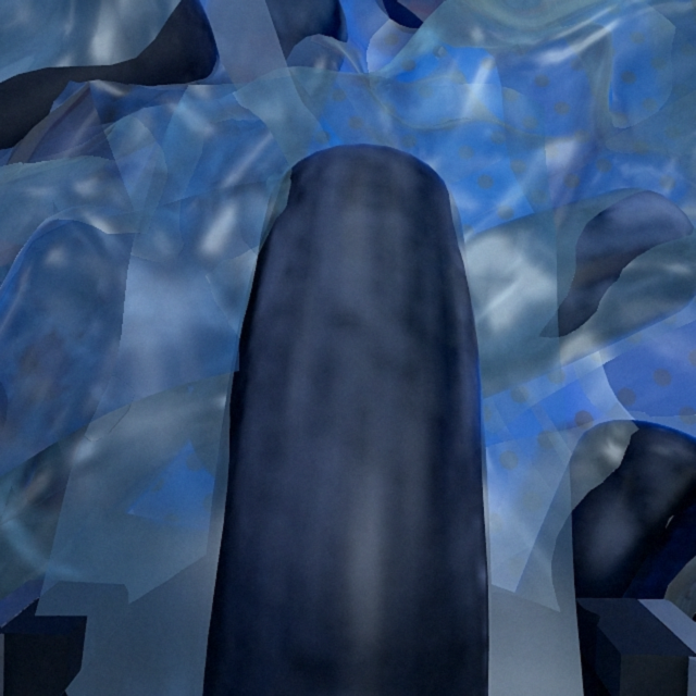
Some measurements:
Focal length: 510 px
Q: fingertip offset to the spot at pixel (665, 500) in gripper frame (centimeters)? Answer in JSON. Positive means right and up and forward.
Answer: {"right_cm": 6.9, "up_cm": 1.2, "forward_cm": 2.9}
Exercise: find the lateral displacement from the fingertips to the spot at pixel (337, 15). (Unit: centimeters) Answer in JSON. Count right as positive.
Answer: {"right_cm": -0.4}
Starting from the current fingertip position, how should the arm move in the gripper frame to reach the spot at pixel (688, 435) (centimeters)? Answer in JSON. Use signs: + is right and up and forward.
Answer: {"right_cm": 8.0, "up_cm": 2.5, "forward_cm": 3.9}
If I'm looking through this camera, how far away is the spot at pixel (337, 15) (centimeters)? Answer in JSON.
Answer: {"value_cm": 15.3}
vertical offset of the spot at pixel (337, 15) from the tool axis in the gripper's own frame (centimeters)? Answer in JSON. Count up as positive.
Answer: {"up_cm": 14.4}
